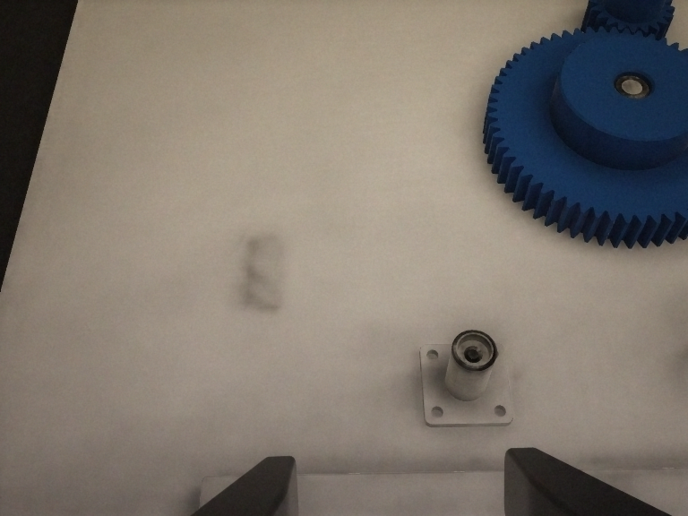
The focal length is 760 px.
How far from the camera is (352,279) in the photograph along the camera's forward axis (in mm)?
170

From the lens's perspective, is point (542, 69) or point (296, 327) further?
point (542, 69)

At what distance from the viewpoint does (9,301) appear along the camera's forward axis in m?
0.17

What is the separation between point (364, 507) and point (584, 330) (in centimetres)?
6.2

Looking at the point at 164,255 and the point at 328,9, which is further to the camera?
the point at 328,9

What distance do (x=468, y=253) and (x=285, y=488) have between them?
0.09 meters

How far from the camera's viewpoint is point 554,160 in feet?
0.57

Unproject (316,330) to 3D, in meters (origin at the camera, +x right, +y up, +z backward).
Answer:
(-0.006, -0.015, -0.163)

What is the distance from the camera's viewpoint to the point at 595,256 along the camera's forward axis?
17.2cm

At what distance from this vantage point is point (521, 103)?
18.4 centimetres

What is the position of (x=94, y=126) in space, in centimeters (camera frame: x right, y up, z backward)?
(-6.4, 3.4, -19.6)

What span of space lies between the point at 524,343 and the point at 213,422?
0.07 meters

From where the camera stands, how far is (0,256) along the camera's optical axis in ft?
0.60

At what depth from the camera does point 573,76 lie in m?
0.17

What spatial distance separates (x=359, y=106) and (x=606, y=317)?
0.267 ft

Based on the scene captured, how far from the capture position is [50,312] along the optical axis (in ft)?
0.55

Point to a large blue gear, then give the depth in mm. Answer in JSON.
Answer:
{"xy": [564, 157], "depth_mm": 174}
